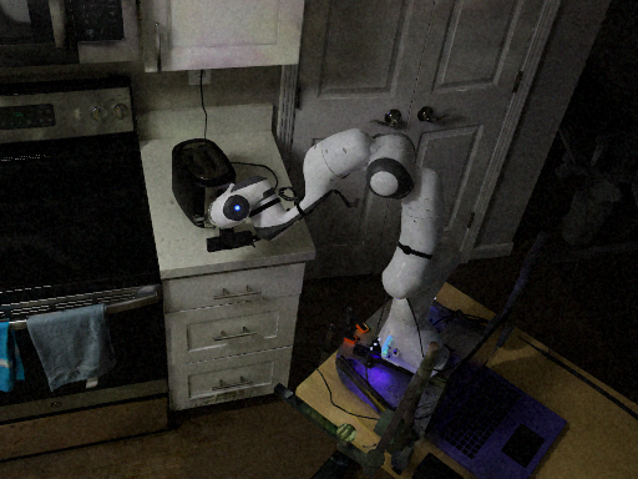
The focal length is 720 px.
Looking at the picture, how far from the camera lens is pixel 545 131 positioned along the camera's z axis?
3.143m

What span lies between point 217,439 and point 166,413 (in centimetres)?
23.7

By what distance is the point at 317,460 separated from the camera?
276.3 centimetres

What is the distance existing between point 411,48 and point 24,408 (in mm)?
1835

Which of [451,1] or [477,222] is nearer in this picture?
[451,1]

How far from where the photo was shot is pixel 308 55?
254.1 centimetres

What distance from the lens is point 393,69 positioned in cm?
266.6

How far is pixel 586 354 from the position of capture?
3.280m

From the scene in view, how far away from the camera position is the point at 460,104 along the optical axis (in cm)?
287.5

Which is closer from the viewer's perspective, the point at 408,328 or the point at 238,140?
the point at 408,328

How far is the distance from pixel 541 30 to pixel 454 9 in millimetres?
405

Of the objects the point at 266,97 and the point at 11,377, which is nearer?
the point at 11,377

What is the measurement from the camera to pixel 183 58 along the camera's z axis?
2.036m

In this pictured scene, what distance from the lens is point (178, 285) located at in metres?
2.235

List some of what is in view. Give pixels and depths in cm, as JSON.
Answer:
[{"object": "cabinet drawer", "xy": [229, 334], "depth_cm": 249.3}, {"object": "oven drawer", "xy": [122, 412], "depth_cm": 259.8}, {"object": "grey blue towel", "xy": [81, 341], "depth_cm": 215.6}, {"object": "laptop", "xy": [506, 417], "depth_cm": 209.3}]

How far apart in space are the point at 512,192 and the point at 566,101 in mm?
505

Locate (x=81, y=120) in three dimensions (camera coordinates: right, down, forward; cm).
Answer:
(-76.6, -38.4, 232.9)

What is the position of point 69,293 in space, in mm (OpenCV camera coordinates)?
(-732, 159, 2117)
